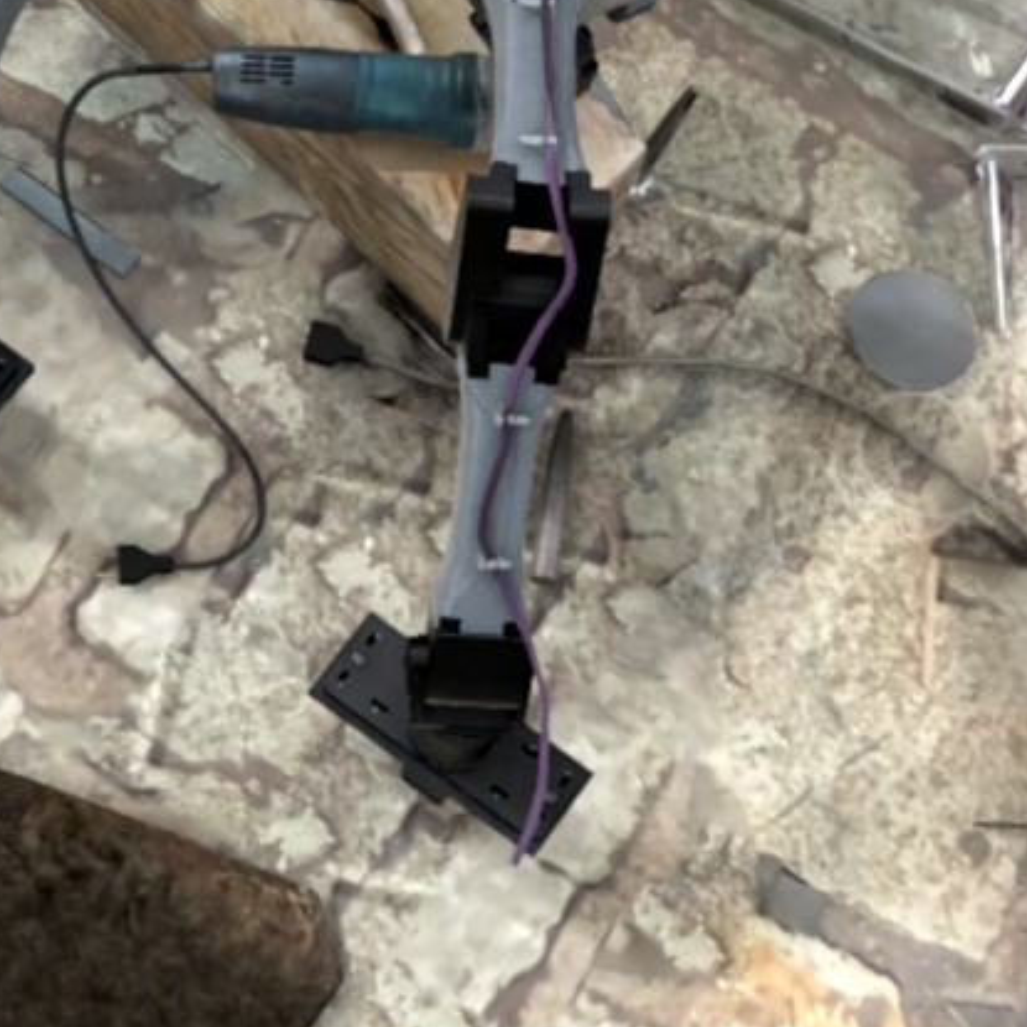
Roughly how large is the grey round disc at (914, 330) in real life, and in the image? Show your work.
Physical size ≈ 12.2 cm
Endpoints: (846, 330), (976, 330)
Apparent size = 976 - 846 = 130 px
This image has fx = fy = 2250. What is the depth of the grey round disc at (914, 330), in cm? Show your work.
Depth = focal length · physical size / apparent size = 2250 · 12.2 / 130 = 211.2 cm
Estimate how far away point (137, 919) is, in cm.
172.5
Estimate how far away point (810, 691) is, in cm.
191.9
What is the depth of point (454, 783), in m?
1.685
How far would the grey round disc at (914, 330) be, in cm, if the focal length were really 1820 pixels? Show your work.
Depth = focal length · physical size / apparent size = 1820 · 12.2 / 130 = 170.8 cm
